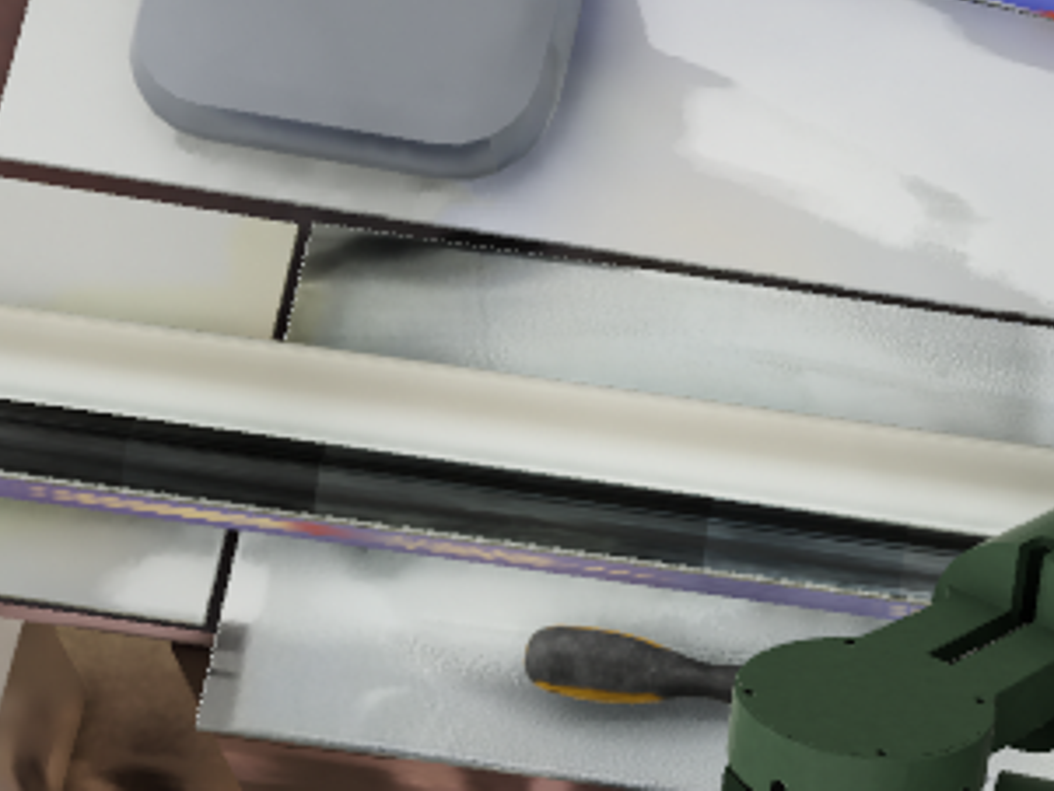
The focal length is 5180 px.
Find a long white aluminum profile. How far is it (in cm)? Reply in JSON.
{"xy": [330, 390], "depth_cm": 233.7}
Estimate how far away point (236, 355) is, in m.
2.341
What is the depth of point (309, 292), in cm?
237.4
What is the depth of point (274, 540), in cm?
232.5
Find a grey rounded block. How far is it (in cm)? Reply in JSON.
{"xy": [435, 89], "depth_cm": 235.7}
